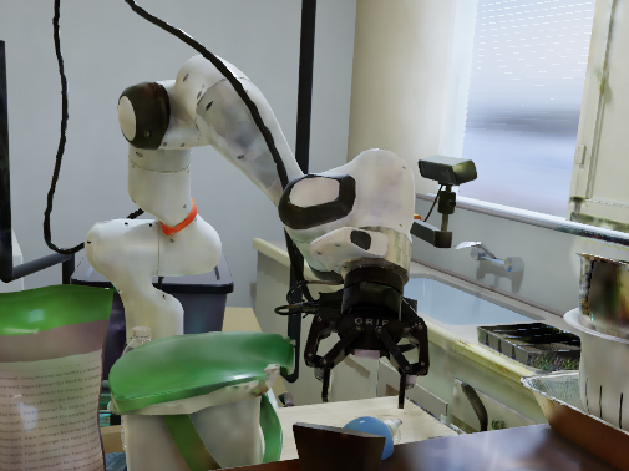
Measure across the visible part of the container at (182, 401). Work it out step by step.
Physical span ≈ 17.9 cm
Edges: (111, 412), (267, 390)
Apparent span = sqrt((267 - 111)^2 + (412 - 390)^2) = 158 px
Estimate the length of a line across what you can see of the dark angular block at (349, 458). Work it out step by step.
Physical span ≈ 9.2 cm
Edges: (296, 447), (379, 465)
Apparent span = sqrt((379 - 296)^2 + (465 - 447)^2) = 85 px
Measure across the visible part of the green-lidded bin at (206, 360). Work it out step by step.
Physical span ≈ 25.4 cm
Edges: (108, 382), (294, 342)
Apparent span = sqrt((294 - 108)^2 + (382 - 342)^2) = 190 px
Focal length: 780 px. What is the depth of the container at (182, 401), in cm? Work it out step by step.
Distance = focal length * physical span / apparent span = 780 * 17.9 / 158 = 88.4 cm
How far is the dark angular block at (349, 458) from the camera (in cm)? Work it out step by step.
Distance = focal length * physical span / apparent span = 780 * 9.2 / 85 = 84.4 cm
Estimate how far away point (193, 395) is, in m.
0.885
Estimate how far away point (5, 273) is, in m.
1.787
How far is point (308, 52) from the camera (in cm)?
179.5
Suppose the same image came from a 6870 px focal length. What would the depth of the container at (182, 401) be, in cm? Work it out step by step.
Distance = focal length * physical span / apparent span = 6870 * 17.9 / 158 = 778.3 cm
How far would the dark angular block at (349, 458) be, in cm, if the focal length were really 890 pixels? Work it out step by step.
Distance = focal length * physical span / apparent span = 890 * 9.2 / 85 = 96.3 cm
